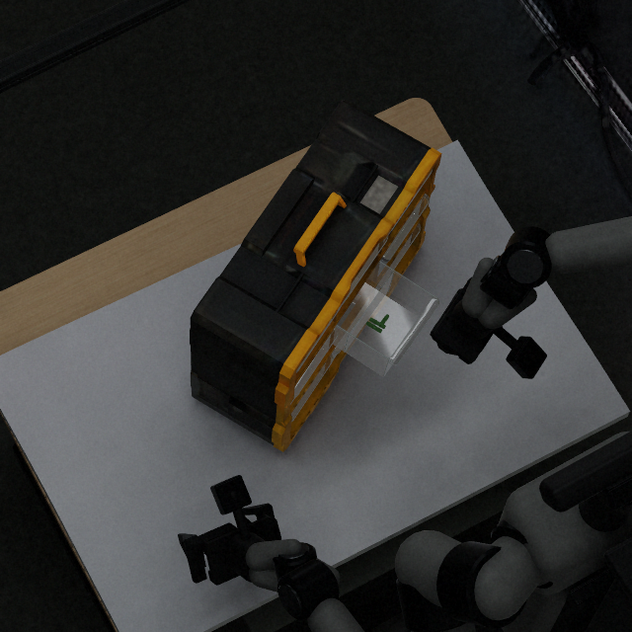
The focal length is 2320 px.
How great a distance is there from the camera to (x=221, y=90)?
4.21 meters

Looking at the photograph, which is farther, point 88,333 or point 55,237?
point 55,237

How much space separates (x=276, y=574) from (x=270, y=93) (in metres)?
1.37

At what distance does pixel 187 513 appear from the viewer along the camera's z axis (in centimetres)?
327.0

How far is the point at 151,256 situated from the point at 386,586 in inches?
30.21

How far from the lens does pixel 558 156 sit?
4183 millimetres

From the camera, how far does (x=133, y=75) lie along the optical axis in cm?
421.1

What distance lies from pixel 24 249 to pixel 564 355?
3.674ft

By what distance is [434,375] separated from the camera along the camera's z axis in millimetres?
3367

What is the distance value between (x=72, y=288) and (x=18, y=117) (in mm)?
832

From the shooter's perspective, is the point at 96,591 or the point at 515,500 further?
the point at 96,591

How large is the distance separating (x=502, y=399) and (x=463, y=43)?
1.10 meters

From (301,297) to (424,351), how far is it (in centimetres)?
36.2

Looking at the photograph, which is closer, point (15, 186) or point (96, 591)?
point (96, 591)

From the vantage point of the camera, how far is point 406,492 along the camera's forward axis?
329.6 centimetres

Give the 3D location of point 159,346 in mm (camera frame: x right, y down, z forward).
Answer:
(-227, 44, 3367)

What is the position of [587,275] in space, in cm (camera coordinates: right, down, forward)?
(47.8, -7.2, 409.4)

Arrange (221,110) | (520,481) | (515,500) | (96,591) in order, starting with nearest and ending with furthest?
1. (515,500)
2. (96,591)
3. (520,481)
4. (221,110)

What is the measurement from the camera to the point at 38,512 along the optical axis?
3.88 m

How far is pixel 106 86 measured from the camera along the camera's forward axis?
4200 millimetres

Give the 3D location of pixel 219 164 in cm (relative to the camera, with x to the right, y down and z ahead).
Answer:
(-17.2, -27.1, 414.8)

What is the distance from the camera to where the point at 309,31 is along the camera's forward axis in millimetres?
4262

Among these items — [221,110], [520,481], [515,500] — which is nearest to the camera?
[515,500]
